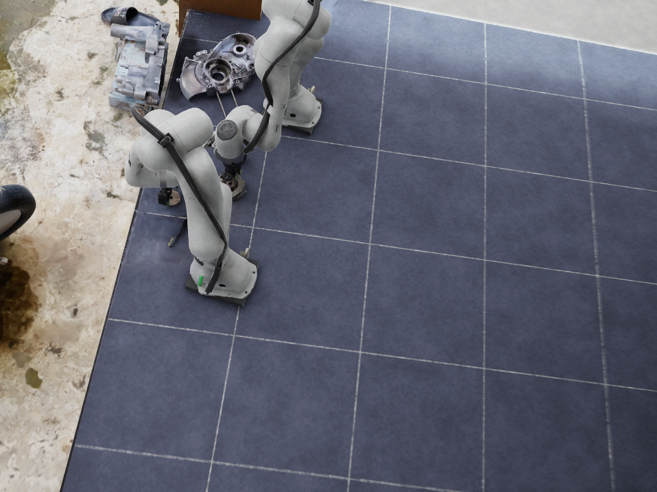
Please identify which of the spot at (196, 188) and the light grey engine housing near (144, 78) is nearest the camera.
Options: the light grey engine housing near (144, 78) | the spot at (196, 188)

the spot at (196, 188)

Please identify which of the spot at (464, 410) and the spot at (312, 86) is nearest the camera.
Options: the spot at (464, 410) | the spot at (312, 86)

the spot at (464, 410)

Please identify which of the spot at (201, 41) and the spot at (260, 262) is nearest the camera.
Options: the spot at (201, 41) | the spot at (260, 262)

the spot at (260, 262)

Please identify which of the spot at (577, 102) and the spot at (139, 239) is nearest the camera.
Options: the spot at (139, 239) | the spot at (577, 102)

the spot at (139, 239)

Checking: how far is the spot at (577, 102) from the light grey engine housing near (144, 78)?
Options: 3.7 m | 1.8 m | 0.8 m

1.8 m

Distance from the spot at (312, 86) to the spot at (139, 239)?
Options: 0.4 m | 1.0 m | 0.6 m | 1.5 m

1.0 m

